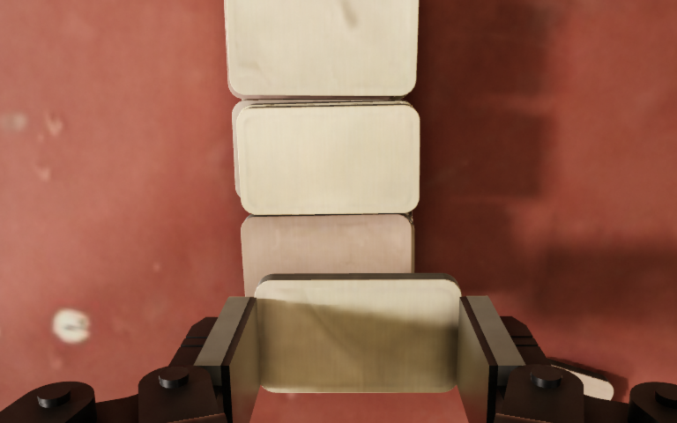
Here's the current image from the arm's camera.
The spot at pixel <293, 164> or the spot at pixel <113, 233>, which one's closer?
the spot at pixel <293, 164>
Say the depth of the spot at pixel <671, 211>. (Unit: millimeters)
203 mm
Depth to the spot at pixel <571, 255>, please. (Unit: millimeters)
207 mm
